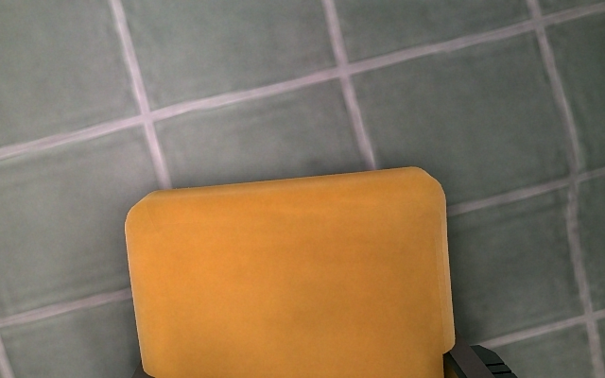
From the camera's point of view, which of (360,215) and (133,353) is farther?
(133,353)

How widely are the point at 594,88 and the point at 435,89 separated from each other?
38 millimetres

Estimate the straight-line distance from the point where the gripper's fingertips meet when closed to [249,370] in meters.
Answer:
0.023

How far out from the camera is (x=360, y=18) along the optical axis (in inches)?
5.85

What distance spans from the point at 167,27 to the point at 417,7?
0.058m

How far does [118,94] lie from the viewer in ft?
0.482

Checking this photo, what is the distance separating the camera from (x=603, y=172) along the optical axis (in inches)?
5.98

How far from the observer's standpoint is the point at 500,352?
0.161m

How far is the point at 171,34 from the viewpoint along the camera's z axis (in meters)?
0.146

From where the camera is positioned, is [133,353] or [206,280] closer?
[206,280]

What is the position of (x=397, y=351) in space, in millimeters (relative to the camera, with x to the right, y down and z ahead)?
(19, 33, 130)

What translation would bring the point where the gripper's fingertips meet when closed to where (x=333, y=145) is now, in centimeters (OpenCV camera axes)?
(0.7, -5.6, 0.1)

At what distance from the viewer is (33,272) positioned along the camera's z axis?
14.8cm

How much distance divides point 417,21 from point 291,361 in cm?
8.3

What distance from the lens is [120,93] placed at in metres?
0.147

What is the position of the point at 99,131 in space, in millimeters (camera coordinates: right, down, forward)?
(-47, -13, 147)

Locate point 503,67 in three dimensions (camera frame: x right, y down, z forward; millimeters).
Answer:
(48, -29, 150)

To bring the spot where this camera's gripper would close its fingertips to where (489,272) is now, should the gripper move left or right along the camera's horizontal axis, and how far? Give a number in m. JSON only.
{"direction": "right", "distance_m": 0.045}

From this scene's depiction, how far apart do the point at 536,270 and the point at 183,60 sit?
0.099 m

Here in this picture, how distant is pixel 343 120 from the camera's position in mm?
149

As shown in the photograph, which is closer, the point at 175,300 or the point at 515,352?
the point at 175,300

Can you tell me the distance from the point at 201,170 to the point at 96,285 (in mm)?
37

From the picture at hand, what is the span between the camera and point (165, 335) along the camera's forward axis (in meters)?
0.128
